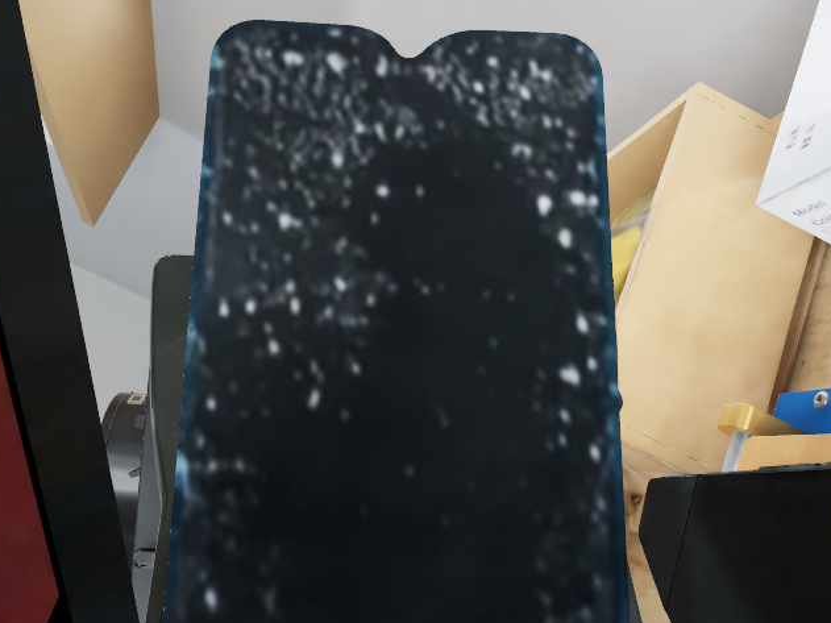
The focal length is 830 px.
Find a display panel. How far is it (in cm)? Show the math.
Pixel: (476, 270)
Endpoints: (187, 335), (616, 335)
Size in pixels = 616 − 187 = 429 px
True size ≈ 7.3 cm
Depth = focal length × true size ÷ size in pixels = 830 × 7.3 ÷ 429 = 14.1 cm
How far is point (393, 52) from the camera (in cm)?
15.4
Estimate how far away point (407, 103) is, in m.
0.151
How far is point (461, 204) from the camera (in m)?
0.147
